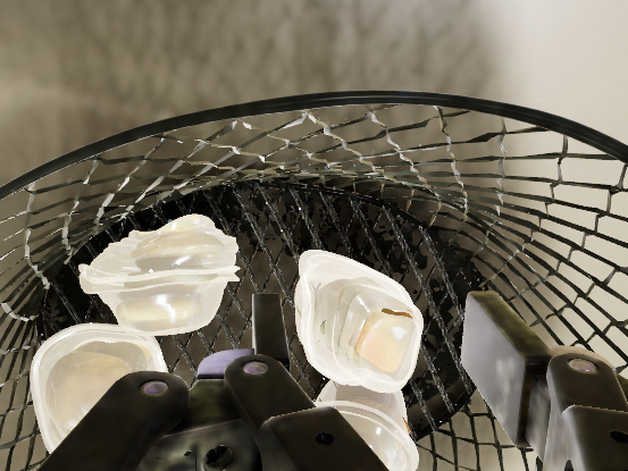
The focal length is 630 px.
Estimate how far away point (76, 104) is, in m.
0.203
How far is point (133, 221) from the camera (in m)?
0.208
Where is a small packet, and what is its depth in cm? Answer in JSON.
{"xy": [374, 336], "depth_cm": 18.8}
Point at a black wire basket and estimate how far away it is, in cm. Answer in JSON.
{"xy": [160, 199], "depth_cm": 16.4}
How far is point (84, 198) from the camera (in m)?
0.125
